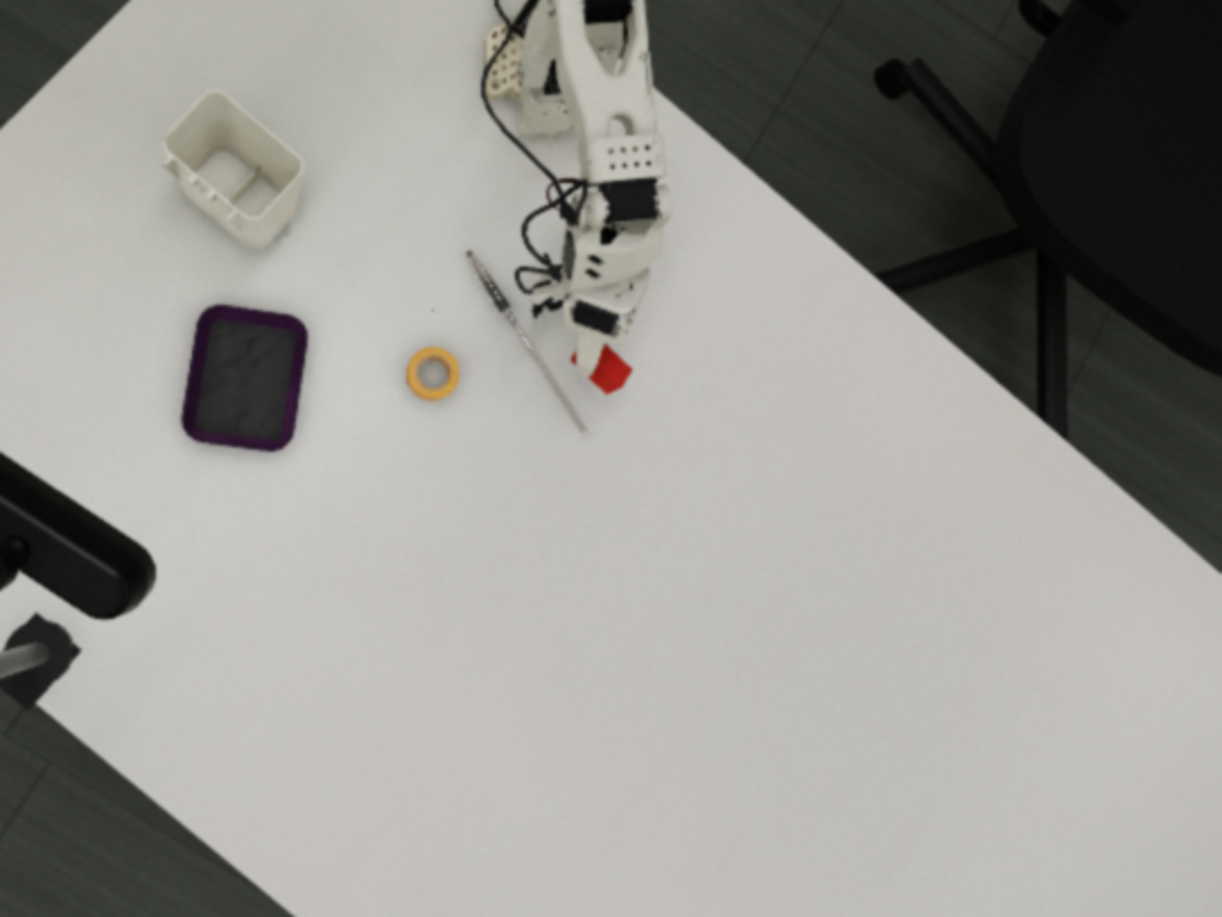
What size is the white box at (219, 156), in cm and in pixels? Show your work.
Actual span ≈ 11.7 cm
Edge pixels: (178, 121), (291, 216)
Apparent span = √((291 - 178)² + (216 - 121)²) = 148 px
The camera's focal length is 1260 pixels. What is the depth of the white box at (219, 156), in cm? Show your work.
Depth = focal length × actual span / apparent span = 1260 × 11.7 / 148 = 99.6 cm
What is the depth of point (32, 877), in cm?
157.8
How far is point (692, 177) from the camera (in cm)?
108.1
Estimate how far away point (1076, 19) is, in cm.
144.4
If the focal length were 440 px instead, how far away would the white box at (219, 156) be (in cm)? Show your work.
Depth = focal length × actual span / apparent span = 440 × 11.7 / 148 = 34.8 cm
